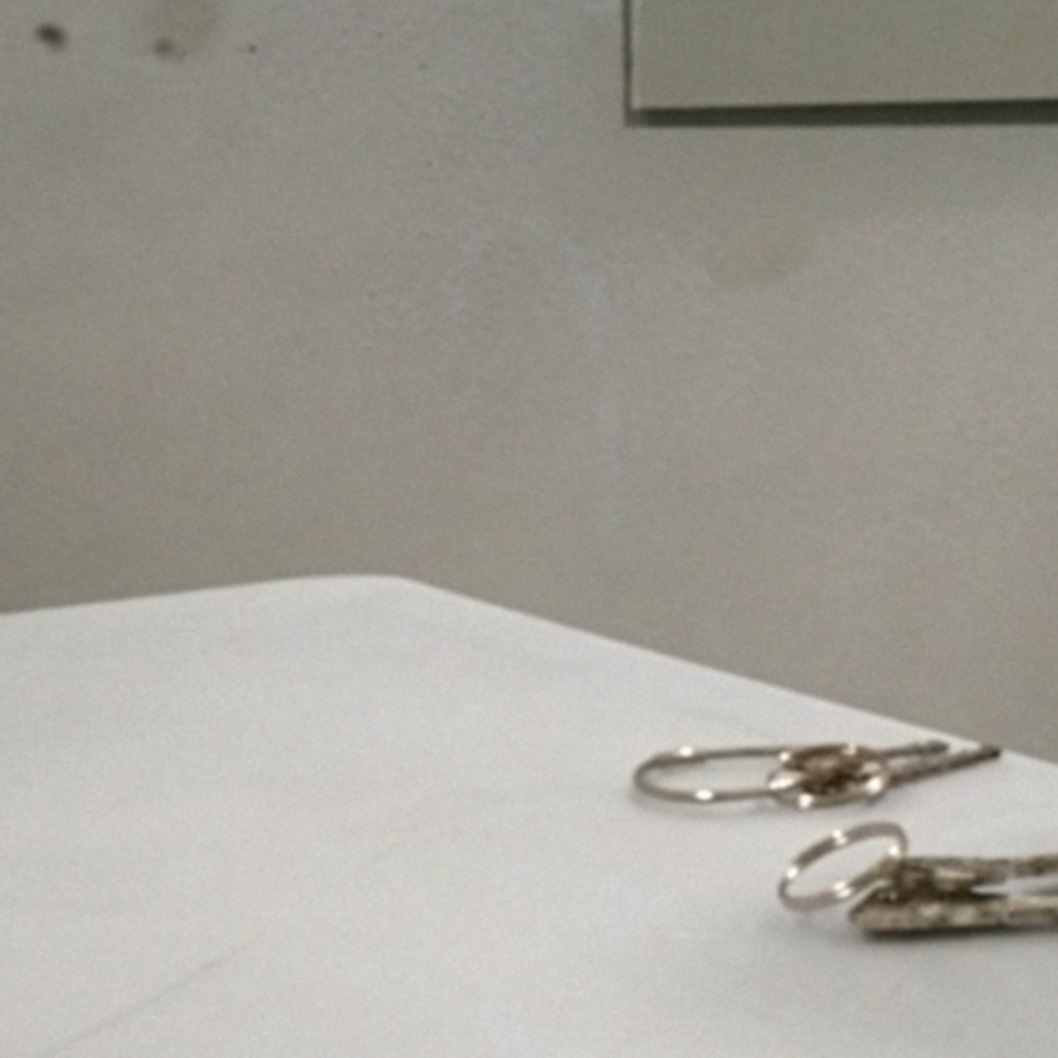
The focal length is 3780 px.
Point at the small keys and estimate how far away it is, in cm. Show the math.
Location: (825, 793)
Edges: (631, 782), (935, 773)
Size in the image = sqrt((935 - 631)^2 + (782 - 773)^2) = 304 px
Physical size: about 5.9 cm
Depth = focal length * physical size / size in the image = 3780 * 5.9 / 304 = 73.4 cm
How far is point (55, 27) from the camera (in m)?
1.099
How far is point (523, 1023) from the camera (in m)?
0.557
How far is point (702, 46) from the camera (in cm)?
120.4
